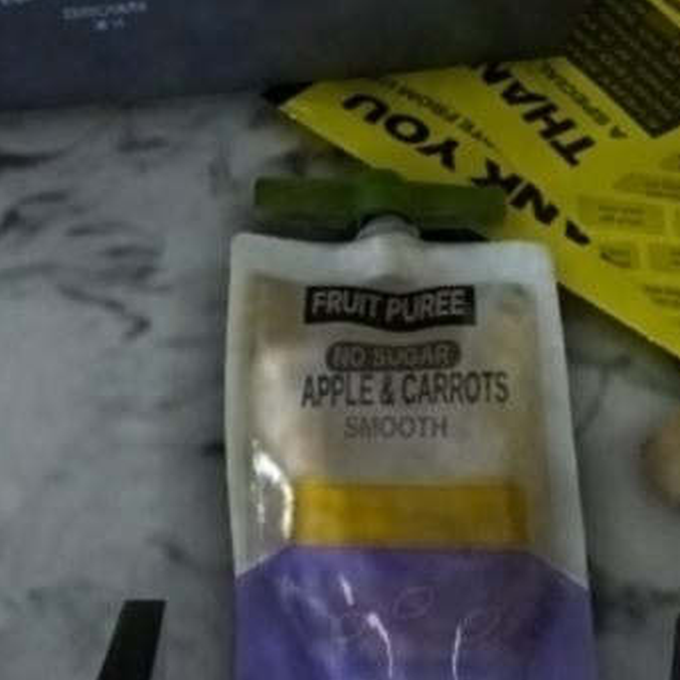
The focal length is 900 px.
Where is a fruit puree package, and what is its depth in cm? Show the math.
Position in the image: (339, 348)
Endpoints: (226, 478), (576, 464)
Size in the image = sqrt((576 - 226)^2 + (478 - 464)^2) = 350 px
True size: about 7.4 cm
Depth = focal length * true size / size in the image = 900 * 7.4 / 350 = 19.0 cm
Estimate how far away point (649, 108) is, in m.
0.255
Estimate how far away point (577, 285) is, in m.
0.222
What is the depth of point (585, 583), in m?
0.178
